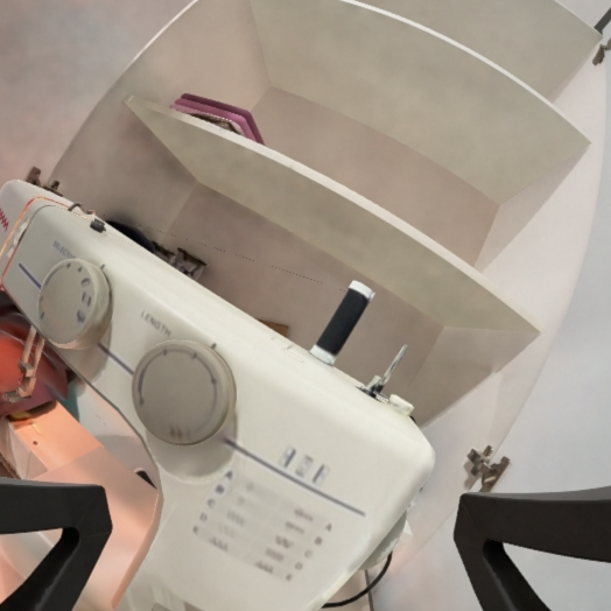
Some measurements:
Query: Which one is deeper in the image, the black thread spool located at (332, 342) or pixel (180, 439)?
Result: black thread spool located at (332, 342)
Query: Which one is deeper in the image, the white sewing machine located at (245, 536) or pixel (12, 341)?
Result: pixel (12, 341)
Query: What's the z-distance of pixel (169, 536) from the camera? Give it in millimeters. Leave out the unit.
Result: 116
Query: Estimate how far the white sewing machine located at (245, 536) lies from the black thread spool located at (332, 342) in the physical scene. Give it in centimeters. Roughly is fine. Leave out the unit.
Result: 13
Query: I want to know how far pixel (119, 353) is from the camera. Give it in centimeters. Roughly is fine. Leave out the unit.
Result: 13
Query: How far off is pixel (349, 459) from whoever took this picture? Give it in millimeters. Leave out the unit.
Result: 123
